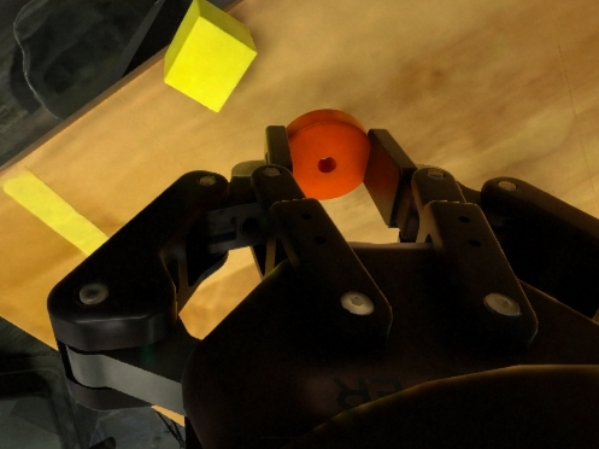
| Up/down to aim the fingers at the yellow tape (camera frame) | down |
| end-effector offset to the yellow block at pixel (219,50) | left: 41 mm; up: 30 mm; forward: 37 mm |
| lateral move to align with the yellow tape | left: 160 mm |
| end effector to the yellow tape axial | 78 mm |
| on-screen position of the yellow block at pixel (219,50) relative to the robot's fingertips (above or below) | above |
